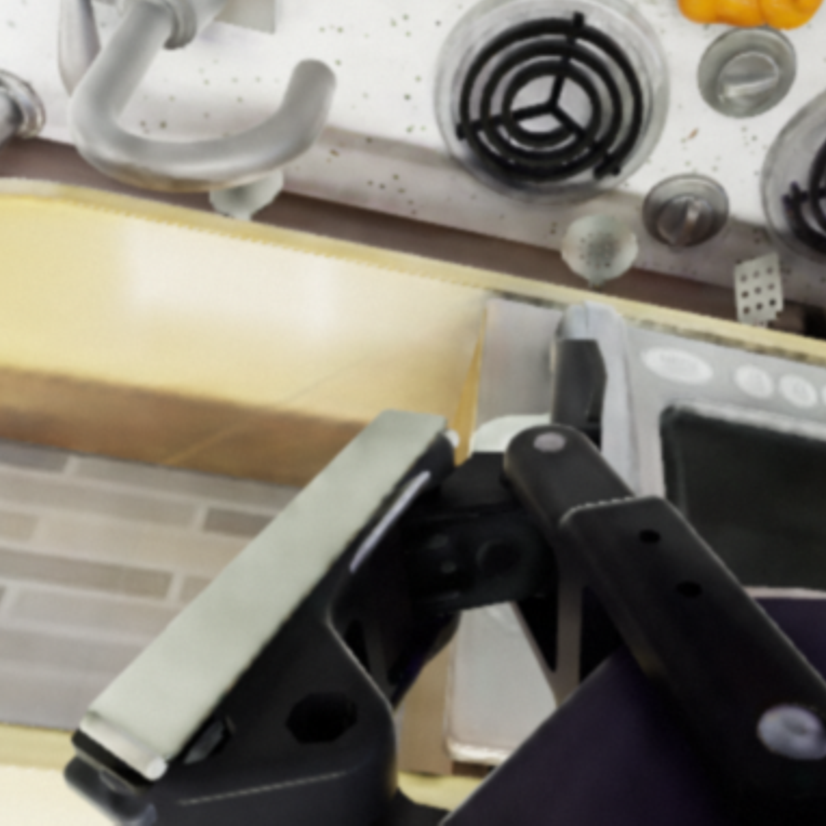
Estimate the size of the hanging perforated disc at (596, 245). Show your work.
True size ≈ 4.1 cm
Endpoints: (574, 222), (623, 272)
Size in the image = √((623 - 574)² + (272 - 222)²) = 70 px
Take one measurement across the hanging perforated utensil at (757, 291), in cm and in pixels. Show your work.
True size ≈ 2.6 cm
Endpoints: (735, 293), (780, 289)
Size in the image = √((780 - 735)² + (293 - 289)²) = 45 px
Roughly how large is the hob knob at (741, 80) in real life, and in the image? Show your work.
True size ≈ 3.3 cm
Endpoints: (716, 80), (777, 80)
Size in the image = 777 - 716 = 61 px
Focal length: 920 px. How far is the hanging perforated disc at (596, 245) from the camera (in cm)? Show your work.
Distance from the camera = focal length · true size / size in the image = 920 · 4.1 / 70 = 53.9 cm
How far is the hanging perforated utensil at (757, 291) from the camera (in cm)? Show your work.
Distance from the camera = focal length · true size / size in the image = 920 · 2.6 / 45 = 53.2 cm
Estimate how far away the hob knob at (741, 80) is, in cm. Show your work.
Distance from the camera = focal length · true size / size in the image = 920 · 3.3 / 61 = 49.8 cm
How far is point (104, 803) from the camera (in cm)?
7.2
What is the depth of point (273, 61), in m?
0.52
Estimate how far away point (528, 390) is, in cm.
29.1
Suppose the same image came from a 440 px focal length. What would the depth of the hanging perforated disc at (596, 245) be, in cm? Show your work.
Distance from the camera = focal length · true size / size in the image = 440 · 4.1 / 70 = 25.8 cm
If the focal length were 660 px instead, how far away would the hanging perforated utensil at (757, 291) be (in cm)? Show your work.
Distance from the camera = focal length · true size / size in the image = 660 · 2.6 / 45 = 38.1 cm
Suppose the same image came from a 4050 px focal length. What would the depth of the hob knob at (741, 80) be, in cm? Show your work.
Distance from the camera = focal length · true size / size in the image = 4050 · 3.3 / 61 = 219.1 cm
